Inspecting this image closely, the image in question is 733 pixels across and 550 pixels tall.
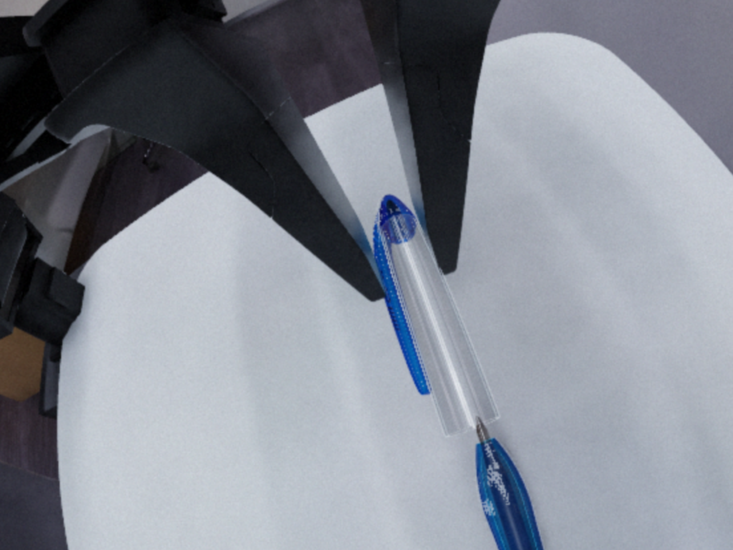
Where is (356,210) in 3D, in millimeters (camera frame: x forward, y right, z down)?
(176, -5, -31)

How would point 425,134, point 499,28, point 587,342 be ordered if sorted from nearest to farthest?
point 425,134
point 587,342
point 499,28

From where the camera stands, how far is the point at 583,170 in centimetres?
14.5

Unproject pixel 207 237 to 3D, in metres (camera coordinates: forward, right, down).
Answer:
(0.206, -0.096, -0.022)

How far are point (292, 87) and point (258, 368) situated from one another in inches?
68.42

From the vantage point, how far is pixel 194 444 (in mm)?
145

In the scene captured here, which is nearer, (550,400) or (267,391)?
(550,400)

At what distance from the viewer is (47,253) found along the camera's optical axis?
3.999 feet

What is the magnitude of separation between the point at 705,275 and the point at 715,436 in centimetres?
6.5

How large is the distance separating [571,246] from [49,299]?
1.081 ft

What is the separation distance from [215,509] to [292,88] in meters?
1.776

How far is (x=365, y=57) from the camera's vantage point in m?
1.514

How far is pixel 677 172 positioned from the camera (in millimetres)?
126

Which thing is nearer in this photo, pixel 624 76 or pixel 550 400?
pixel 550 400

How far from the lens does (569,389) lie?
0.109 metres

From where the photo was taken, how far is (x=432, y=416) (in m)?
0.121

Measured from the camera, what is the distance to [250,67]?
60 millimetres
